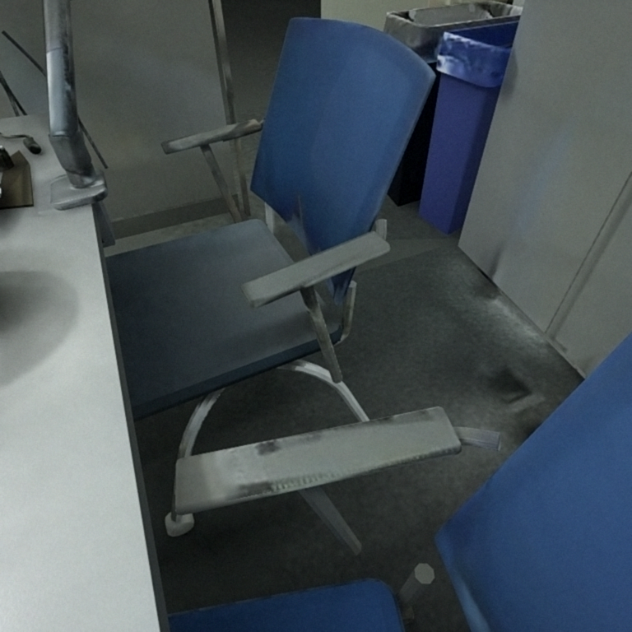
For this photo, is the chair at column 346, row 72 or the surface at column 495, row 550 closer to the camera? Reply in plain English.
Should be the surface at column 495, row 550.
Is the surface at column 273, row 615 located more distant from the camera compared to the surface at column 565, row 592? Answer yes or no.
yes
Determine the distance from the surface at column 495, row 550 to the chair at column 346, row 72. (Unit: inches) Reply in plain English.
Around 29.2 in.
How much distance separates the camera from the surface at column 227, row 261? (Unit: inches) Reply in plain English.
37.6 in from the camera.
